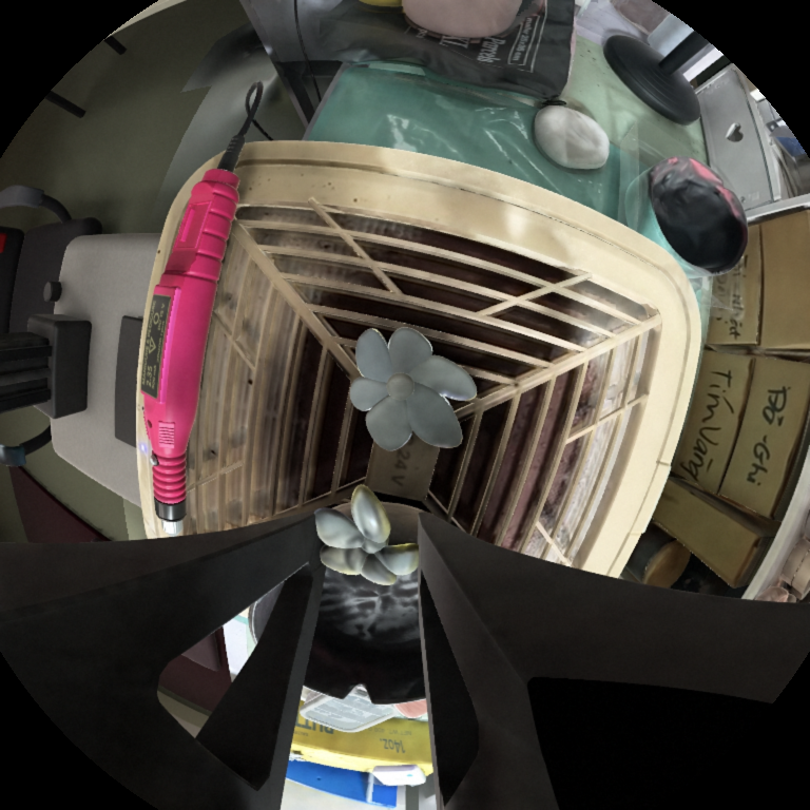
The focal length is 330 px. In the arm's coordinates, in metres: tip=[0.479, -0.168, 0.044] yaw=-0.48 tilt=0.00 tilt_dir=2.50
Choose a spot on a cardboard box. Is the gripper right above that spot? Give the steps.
Cardboard box: pixel (720, 435)
Where the gripper would land: (381, 480)
Gap right in the image ≈ 0.223 m
Gap up in the image ≈ 0.000 m
Image right, in the arm's axes = (cos(yaw), sin(yaw)) = (cos(-0.48), sin(-0.48)) = (0.887, -0.462)
Image up, in the arm's axes = (-sin(yaw), cos(yaw)) = (0.462, 0.887)
Move = gap right · image right + gap up · image up = 0.223 · (0.887, -0.462) + 0.000 · (0.462, 0.887) = (0.198, -0.103) m
New position = tip + move = (0.479, -0.168) + (0.198, -0.103) = (0.677, -0.271) m
Distance to move = √(0.198² + (-0.103)²) = 0.223 m
Lined up (within 0.02 m)? 0.223 ≥ 0.02, so no
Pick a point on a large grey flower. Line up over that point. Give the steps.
Large grey flower: pixel (405, 377)
Where the gripper would land: (381, 480)
Gap right in the image ≈ 0.009 m
Gap up in the image ≈ 0.036 m
Image right, in the arm's axes = (cos(yaw), sin(yaw)) = (cos(-0.48), sin(-0.48)) = (0.887, -0.462)
Image up, in the arm's axes = (-sin(yaw), cos(yaw)) = (0.462, 0.887)
Move = gap right · image right + gap up · image up = 0.009 · (0.887, -0.462) + 0.036 · (0.462, 0.887) = (0.025, 0.028) m
New position = tip + move = (0.479, -0.168) + (0.025, 0.028) = (0.504, -0.140) m
Distance to move = √(0.025² + 0.028²) = 0.038 m
Already lined up (within 0.02 m)? 0.038 ≥ 0.02, so no
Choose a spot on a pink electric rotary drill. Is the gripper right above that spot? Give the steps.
Pink electric rotary drill: pixel (173, 384)
Where the gripper would land: (381, 480)
Gap right in the image ≈ -0.065 m
Gap up in the image ≈ 0.036 m
Image right, in the arm's axes = (cos(yaw), sin(yaw)) = (cos(-0.48), sin(-0.48)) = (0.887, -0.462)
Image up, in the arm's axes = (-sin(yaw), cos(yaw)) = (0.462, 0.887)
Move = gap right · image right + gap up · image up = -0.065 · (0.887, -0.462) + 0.036 · (0.462, 0.887) = (-0.041, 0.062) m
New position = tip + move = (0.479, -0.168) + (-0.041, 0.062) = (0.438, -0.106) m
Distance to move = √((-0.041)² + 0.062²) = 0.074 m
Lined up (within 0.02 m)? 0.074 ≥ 0.02, so no
